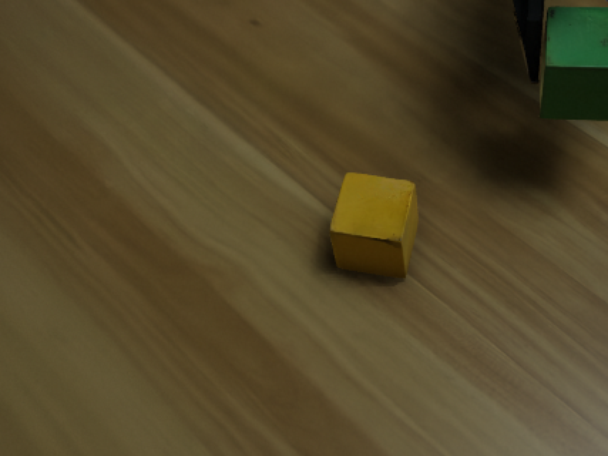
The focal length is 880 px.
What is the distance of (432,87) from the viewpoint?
546 millimetres

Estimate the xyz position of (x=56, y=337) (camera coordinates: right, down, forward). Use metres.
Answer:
(-0.137, 0.060, 0.490)

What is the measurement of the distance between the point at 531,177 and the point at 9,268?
30.7 cm

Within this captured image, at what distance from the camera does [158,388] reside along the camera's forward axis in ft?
1.523

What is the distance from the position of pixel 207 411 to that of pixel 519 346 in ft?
0.533

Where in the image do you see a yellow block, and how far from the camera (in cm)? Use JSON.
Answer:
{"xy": [358, 241], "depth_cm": 45.4}

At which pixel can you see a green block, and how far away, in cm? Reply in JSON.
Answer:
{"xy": [573, 69], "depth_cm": 40.8}

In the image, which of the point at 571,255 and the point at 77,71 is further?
the point at 77,71

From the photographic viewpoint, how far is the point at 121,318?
19.31 inches

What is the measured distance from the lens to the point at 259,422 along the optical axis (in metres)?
0.445

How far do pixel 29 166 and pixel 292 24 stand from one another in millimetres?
195

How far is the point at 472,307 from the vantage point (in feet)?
1.514

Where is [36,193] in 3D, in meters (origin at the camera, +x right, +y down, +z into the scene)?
(-0.165, -0.022, 0.548)

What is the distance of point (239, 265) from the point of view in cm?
49.7

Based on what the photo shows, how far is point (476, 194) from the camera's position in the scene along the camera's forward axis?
1.636 ft

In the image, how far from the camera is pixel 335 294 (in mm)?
478

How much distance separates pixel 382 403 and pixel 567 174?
6.73 inches

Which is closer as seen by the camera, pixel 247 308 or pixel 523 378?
pixel 523 378

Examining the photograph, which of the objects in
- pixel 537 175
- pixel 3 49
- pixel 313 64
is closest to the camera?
pixel 537 175
